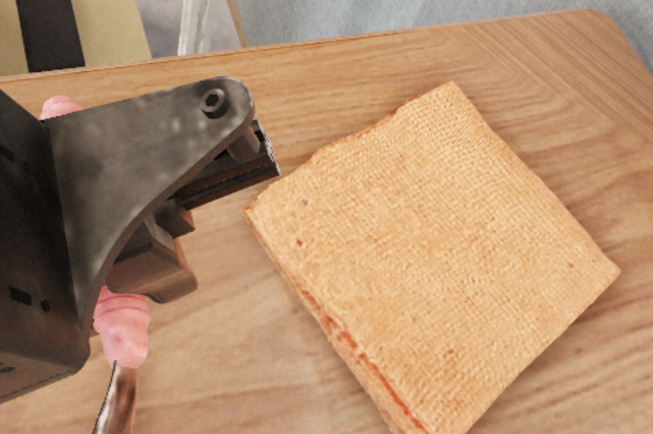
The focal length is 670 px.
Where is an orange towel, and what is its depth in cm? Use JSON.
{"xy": [400, 242], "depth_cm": 24.0}
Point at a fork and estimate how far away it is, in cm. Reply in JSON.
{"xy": [118, 333], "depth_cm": 15.2}
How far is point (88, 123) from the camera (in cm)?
12.4
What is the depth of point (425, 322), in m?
0.226
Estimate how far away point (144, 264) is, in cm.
13.6
